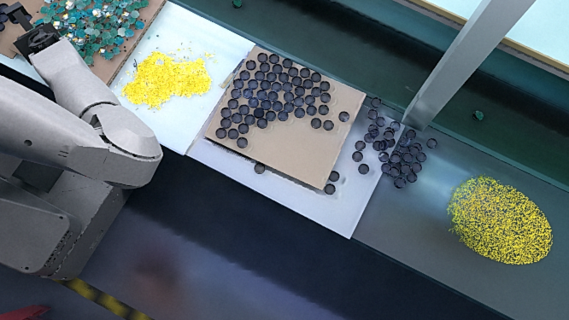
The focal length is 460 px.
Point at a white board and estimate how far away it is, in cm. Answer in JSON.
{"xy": [183, 130], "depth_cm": 126.6}
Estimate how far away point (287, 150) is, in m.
1.242
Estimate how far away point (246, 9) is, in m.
1.403
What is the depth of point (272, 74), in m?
1.305
